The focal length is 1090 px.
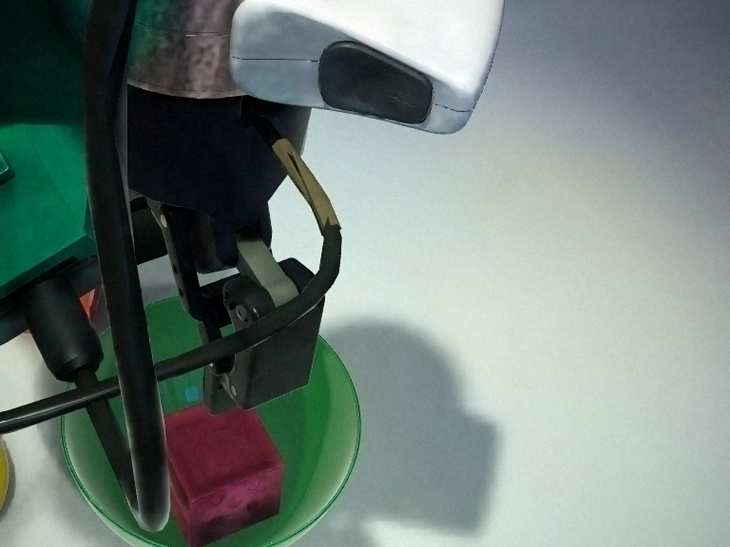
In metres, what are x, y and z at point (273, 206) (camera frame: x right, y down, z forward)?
(-0.063, -0.046, 0.751)

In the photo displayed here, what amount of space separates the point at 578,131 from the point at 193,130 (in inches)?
22.60

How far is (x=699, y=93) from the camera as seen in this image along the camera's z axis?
0.894m

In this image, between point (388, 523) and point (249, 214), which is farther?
point (388, 523)

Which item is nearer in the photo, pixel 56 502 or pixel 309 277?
pixel 309 277

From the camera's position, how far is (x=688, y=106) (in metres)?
0.882

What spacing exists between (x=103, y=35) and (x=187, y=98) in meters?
0.185

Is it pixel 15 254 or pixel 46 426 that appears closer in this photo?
pixel 15 254

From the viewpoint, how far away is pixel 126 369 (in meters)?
0.149

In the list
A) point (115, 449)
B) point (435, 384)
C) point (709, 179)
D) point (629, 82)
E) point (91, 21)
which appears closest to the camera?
point (91, 21)

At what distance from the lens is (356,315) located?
707mm

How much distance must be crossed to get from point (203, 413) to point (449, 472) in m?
0.158

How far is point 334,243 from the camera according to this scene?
0.290 metres

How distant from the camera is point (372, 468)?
0.642 m

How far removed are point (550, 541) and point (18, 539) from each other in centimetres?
29.9

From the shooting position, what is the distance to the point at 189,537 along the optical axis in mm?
578

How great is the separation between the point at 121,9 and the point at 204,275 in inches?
23.09

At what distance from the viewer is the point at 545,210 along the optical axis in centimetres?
78.8

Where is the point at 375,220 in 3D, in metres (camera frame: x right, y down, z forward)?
(0.008, -0.037, 0.757)

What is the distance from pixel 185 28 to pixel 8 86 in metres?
0.049

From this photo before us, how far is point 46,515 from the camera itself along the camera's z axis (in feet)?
1.950

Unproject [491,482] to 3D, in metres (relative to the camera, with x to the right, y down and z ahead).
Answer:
(0.076, 0.125, 0.649)

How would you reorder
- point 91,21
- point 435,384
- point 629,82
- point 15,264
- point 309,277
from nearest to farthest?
1. point 91,21
2. point 15,264
3. point 309,277
4. point 435,384
5. point 629,82
